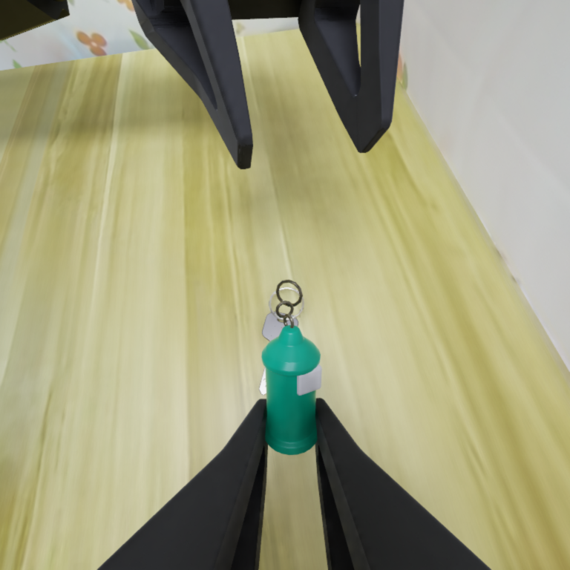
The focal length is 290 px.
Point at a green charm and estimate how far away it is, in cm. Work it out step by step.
Position in the image: (296, 372)
Edges: (265, 368), (320, 365)
Span in the image = sqrt((320 - 265)^2 + (368 - 365)^2) = 55 px
Real span ≈ 1.6 cm
Depth = focal length * real span / span in the image = 290 * 1.6 / 55 = 8.4 cm
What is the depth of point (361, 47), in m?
0.077
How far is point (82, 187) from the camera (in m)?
0.298
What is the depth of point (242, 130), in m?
0.068
